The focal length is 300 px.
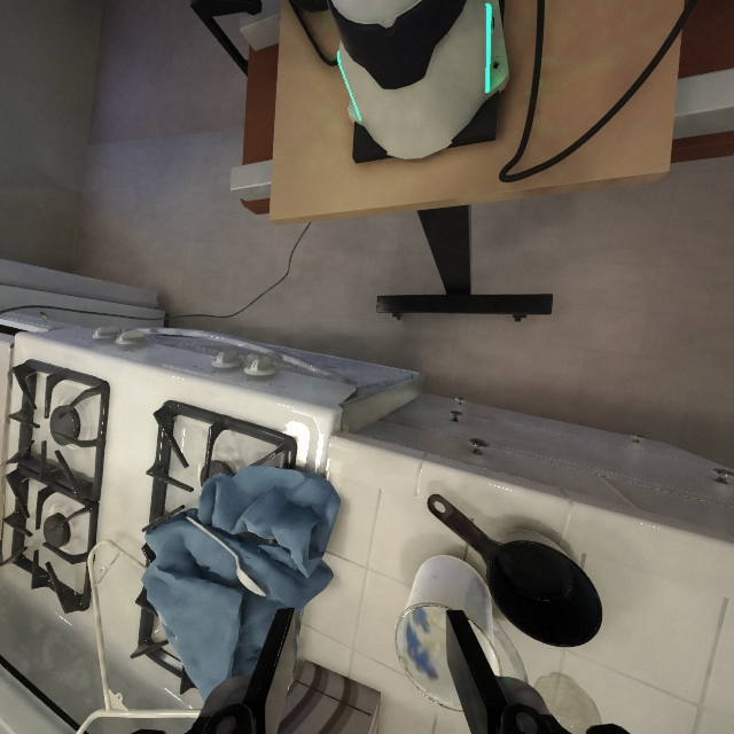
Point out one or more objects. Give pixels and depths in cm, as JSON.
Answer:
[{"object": "white hanger", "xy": [120, 709], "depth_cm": 40.2}, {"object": "burner grate", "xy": [25, 375], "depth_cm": 61.4}]

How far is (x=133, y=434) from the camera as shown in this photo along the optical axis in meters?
0.542

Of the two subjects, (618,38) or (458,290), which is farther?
(458,290)

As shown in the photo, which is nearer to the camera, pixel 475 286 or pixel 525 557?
pixel 525 557

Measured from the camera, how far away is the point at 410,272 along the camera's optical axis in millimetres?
1296

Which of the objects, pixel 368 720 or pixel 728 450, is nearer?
pixel 368 720

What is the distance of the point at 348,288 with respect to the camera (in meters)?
1.390

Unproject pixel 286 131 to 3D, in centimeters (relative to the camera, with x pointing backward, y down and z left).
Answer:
(-44.4, -34.3, 11.8)

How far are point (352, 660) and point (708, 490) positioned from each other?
597 mm

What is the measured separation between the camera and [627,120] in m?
0.303

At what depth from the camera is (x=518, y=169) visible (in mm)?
337

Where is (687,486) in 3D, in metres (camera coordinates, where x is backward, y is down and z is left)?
(-0.483, 0.190, -0.508)

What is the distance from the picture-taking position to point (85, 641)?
582mm

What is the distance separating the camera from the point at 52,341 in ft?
2.022

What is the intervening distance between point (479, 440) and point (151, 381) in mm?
551

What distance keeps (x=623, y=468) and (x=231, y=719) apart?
2.183 feet

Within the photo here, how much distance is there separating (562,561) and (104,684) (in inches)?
24.39

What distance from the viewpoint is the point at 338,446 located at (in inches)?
15.77
